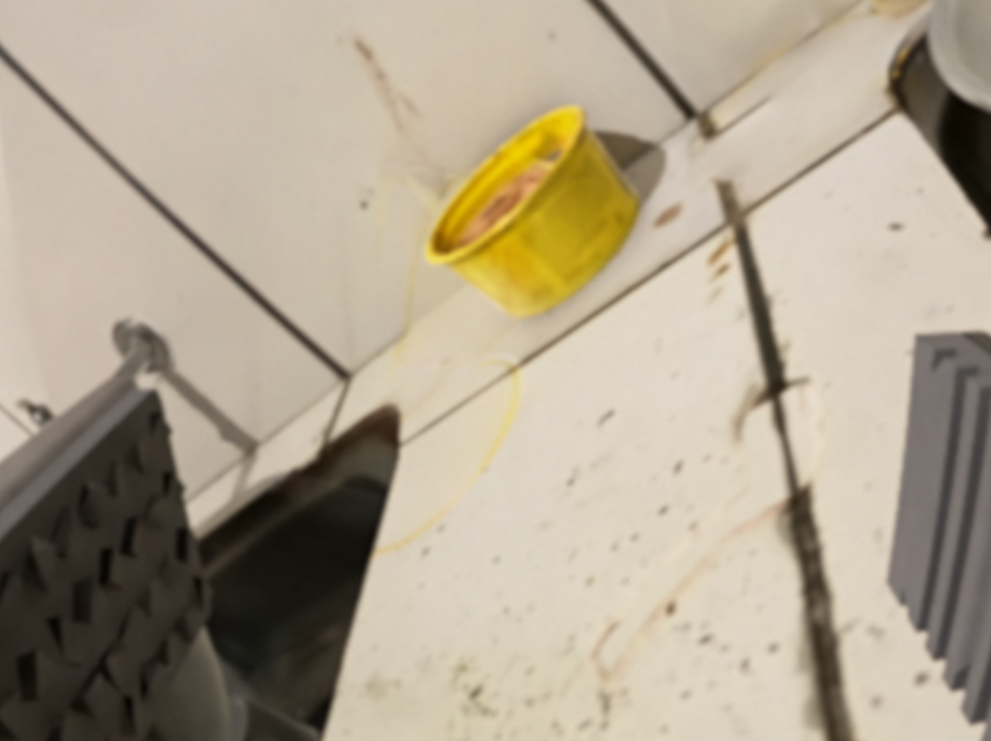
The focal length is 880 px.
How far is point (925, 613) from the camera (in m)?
0.07
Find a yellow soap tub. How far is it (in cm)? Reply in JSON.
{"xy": [569, 213], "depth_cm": 44.1}
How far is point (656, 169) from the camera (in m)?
0.51
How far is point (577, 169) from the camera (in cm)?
44.0
